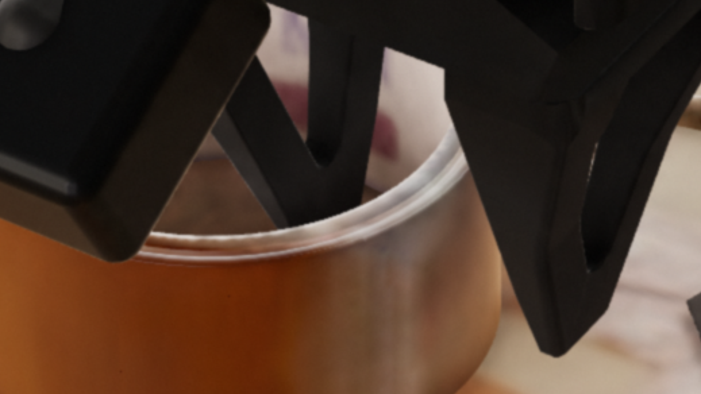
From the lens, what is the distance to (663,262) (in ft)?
2.95

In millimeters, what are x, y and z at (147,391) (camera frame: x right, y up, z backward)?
(-31, -30, -846)

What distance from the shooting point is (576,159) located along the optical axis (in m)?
0.78

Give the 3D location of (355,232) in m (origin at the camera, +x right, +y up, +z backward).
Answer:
(0.001, -0.005, -0.836)

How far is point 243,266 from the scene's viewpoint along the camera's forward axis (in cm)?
83.0

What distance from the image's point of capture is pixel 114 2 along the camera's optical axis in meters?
0.72

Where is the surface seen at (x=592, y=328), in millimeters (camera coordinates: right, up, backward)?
(38, -21, -886)

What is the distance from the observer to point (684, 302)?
2.924ft

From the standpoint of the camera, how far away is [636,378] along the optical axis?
876 millimetres

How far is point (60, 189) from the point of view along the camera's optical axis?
0.71 m

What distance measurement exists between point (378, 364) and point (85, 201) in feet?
0.47

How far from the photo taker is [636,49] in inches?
30.61

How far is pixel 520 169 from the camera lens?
0.78 m

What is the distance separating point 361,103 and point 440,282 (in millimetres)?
30
